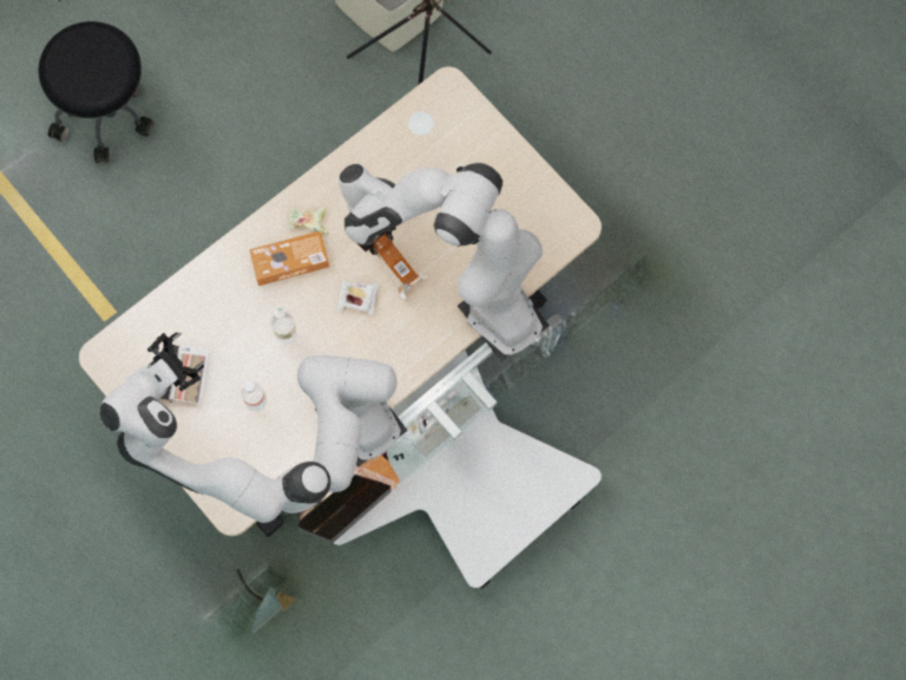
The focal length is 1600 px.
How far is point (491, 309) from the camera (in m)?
4.396
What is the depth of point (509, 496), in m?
4.936
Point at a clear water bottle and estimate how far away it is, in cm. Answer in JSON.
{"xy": [287, 335], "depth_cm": 442.1}
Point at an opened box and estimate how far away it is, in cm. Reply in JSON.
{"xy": [382, 249], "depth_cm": 449.0}
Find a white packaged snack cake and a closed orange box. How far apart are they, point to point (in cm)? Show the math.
White packaged snack cake: at (354, 295), depth ~ 452.2 cm
Closed orange box: at (286, 262), depth ~ 452.4 cm
Gap in the image plane ~ 21.5 cm
Depth gap = 452.4 - 452.2 = 0.2 cm
Distance = sqrt(gap in the image plane**2 + depth gap**2) = sqrt(21.5**2 + 0.2**2) = 21.5 cm
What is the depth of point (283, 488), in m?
3.884
